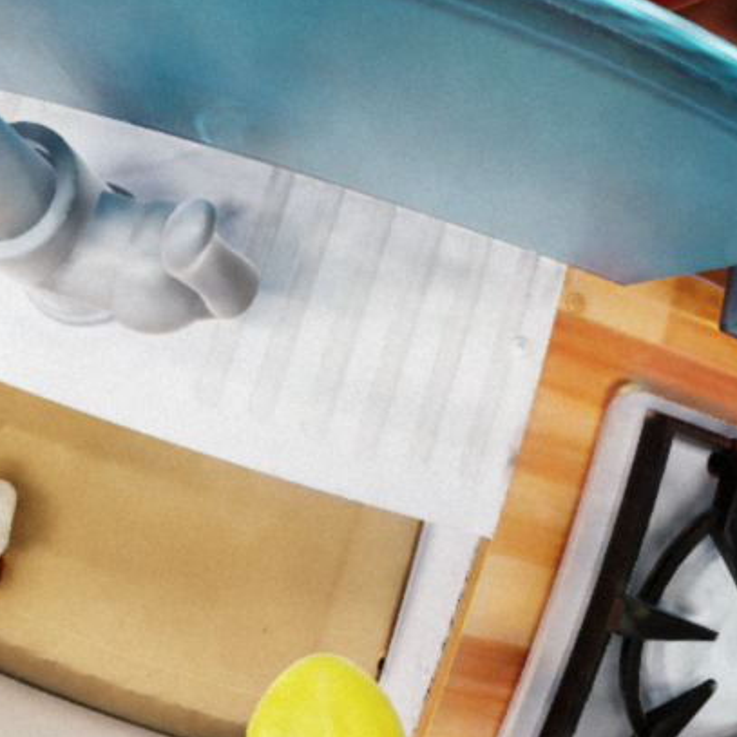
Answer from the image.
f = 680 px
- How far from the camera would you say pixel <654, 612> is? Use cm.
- 19.5 cm
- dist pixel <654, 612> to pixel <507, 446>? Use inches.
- 3.0 in
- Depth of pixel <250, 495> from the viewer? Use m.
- 0.308 m
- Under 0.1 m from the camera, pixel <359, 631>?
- no
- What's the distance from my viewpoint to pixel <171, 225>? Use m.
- 0.119 m
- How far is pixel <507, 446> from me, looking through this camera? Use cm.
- 23.0 cm
